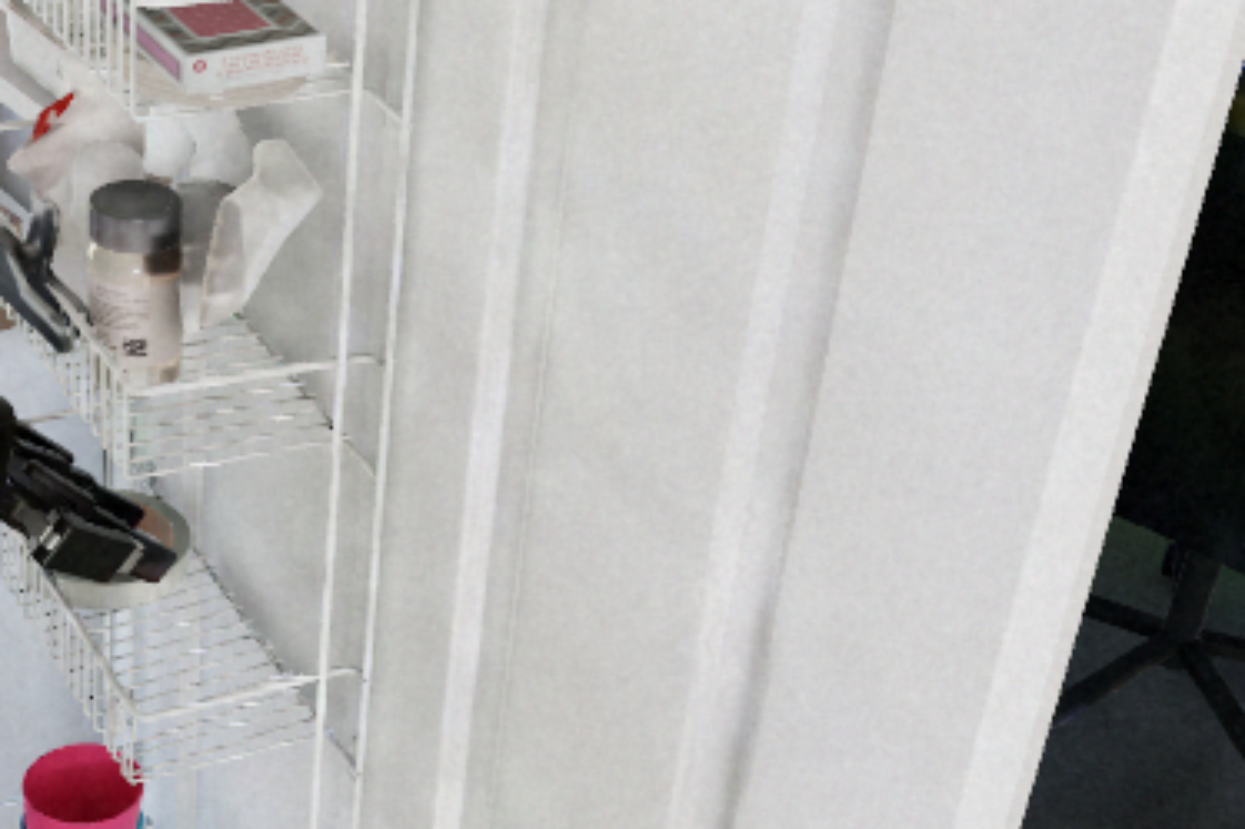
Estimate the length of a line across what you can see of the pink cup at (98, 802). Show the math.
True size ≈ 7.4 cm
Opposite edges: (24, 802), (143, 802)
Apparent size = 143 − 24 = 119 px
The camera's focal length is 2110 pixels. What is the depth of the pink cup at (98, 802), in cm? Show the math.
Depth = focal length × true size ÷ apparent size = 2110 × 7.4 ÷ 119 = 131.2 cm
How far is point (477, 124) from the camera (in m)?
0.906
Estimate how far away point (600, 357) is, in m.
0.868
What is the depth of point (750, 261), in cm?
76.9
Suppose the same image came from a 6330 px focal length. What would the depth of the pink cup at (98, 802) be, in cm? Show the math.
Depth = focal length × true size ÷ apparent size = 6330 × 7.4 ÷ 119 = 393.6 cm
